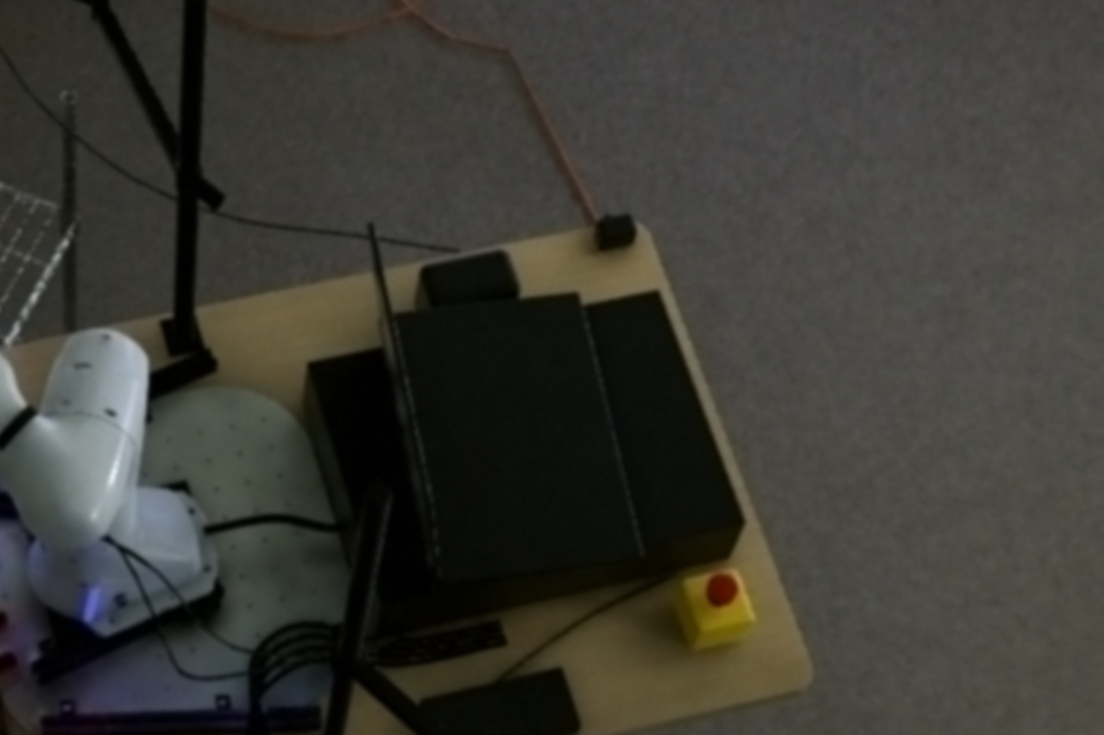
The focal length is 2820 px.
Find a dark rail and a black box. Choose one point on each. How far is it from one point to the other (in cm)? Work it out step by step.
Dark rail: pixel (151, 719), depth ~ 331.2 cm
Black box: pixel (488, 398), depth ~ 340.9 cm
Offset in the image plane ~ 55.3 cm
Depth offset = 340.9 - 331.2 = 9.7 cm
Total distance = sqrt(offset in the image plane**2 + depth offset**2) = sqrt(55.3**2 + 9.7**2) = 56.1 cm
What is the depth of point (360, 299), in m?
3.618
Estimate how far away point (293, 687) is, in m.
3.362
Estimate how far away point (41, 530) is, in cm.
301.5
